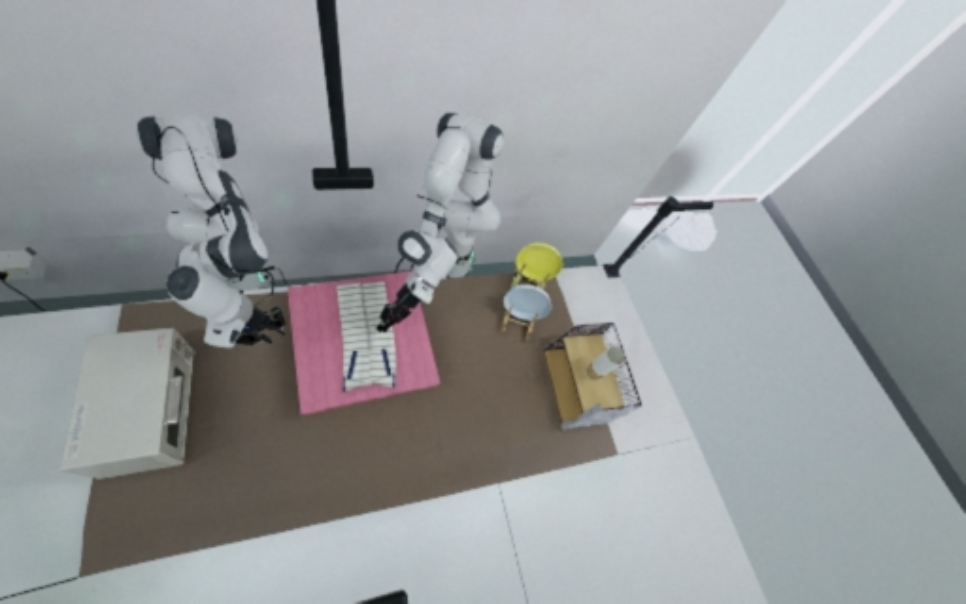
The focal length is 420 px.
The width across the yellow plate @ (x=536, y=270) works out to 18cm.
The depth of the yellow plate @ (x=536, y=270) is 172cm.
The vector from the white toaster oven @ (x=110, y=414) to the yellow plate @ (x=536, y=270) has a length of 139cm.
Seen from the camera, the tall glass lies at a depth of 142cm.
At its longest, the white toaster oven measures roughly 39cm.
